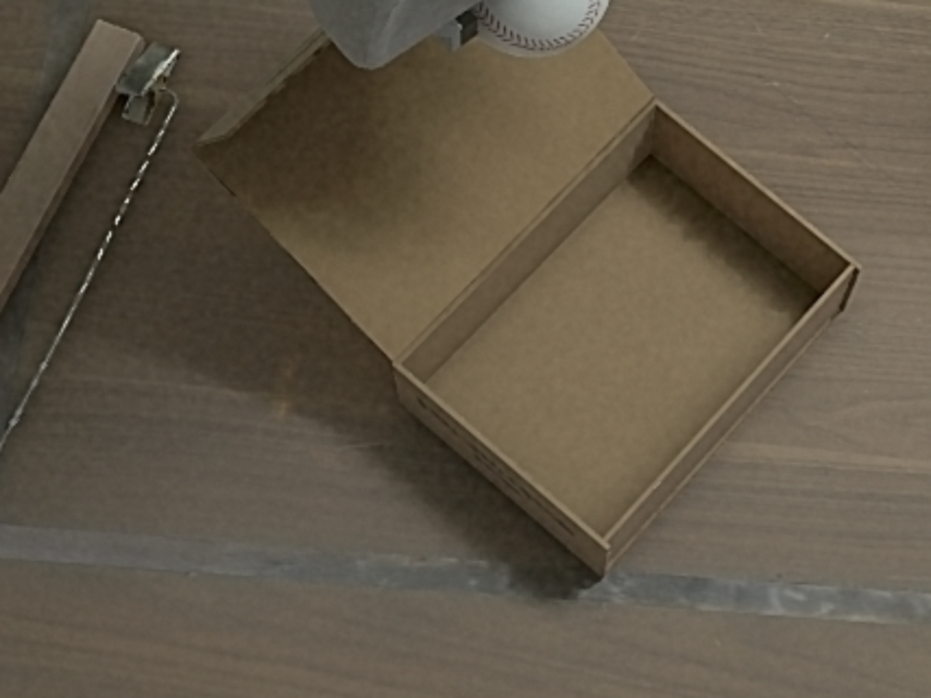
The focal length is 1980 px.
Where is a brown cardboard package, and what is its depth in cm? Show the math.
Location: (666, 347)
Endpoints: (305, 41), (736, 429)
Size in pixels = sqrt((736 - 305)**2 + (429 - 41)**2) = 580 px
Physical size ~ 29.2 cm
Distance from the camera = focal length * physical size / size in pixels = 1980 * 29.2 / 580 = 99.7 cm
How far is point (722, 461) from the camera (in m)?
1.076
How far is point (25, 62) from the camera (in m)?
1.115
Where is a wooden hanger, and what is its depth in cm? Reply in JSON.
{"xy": [118, 62], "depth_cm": 110.3}
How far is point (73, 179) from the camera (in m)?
1.095
